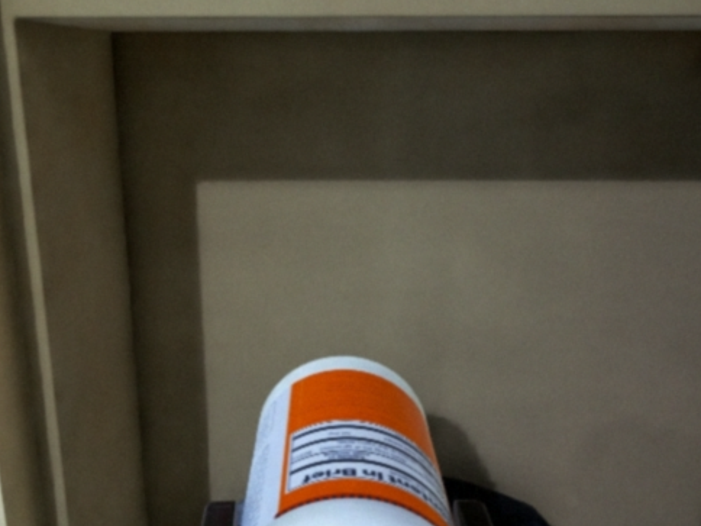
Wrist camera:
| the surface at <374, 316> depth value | 31.5 centimeters |
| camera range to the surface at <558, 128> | 29.6 centimeters |
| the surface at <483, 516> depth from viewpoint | 16.5 centimeters |
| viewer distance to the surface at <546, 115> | 29.4 centimeters |
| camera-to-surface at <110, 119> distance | 27.9 centimeters |
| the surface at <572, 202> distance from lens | 30.4 centimeters |
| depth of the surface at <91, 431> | 25.7 centimeters |
